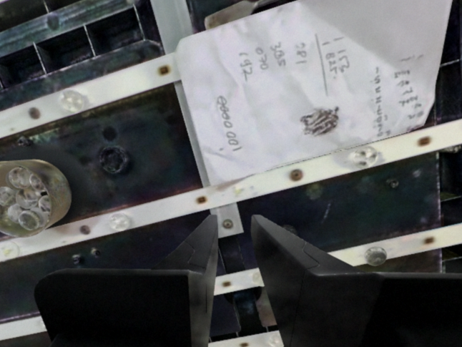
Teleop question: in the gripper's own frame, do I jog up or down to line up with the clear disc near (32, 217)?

For pointing at the clear disc near (32, 217), the required vertical shift in the tool frame is down.

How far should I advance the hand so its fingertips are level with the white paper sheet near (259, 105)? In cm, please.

That'd be 5.3cm.

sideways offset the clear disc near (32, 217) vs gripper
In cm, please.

14.1cm left, roughly.

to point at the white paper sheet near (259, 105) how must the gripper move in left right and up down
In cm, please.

Slide 1.9cm right and 5.8cm up.

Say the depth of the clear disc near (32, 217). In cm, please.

Approximately 15.4cm.

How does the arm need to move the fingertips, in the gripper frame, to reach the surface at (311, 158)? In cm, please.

To get to the surface at (311, 158): 6.0cm right, 2.3cm up and 5.5cm forward.

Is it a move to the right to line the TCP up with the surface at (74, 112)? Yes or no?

No

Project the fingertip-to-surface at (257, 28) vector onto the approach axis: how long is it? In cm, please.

Something like 5.9cm.

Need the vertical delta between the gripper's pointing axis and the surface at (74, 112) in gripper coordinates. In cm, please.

I'd say 5.4cm up.

